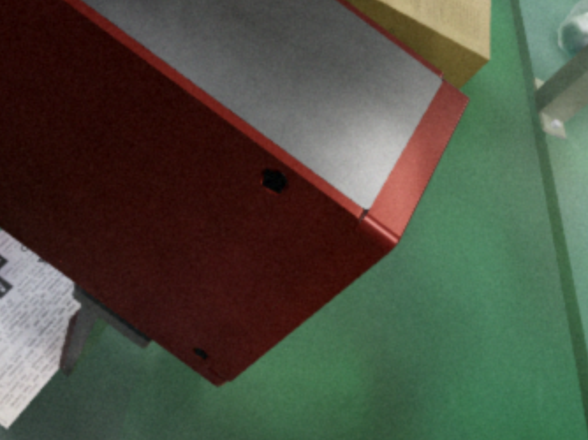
The spot at pixel (474, 43) is less than 100 centimetres from camera, true? Reply YES or NO. YES
So how far is the spot at pixel (428, 157) from the spot at pixel (455, 298)? Reply in plain English. Measured in 3D, the distance from the spot at pixel (428, 157) to the spot at pixel (455, 298) is 44.7 centimetres.
distance the spot at pixel (219, 124) and the spot at pixel (238, 101)
Reply in plain English. The real-world distance between the spot at pixel (219, 124) and the spot at pixel (238, 101) is approximately 0.5 centimetres.
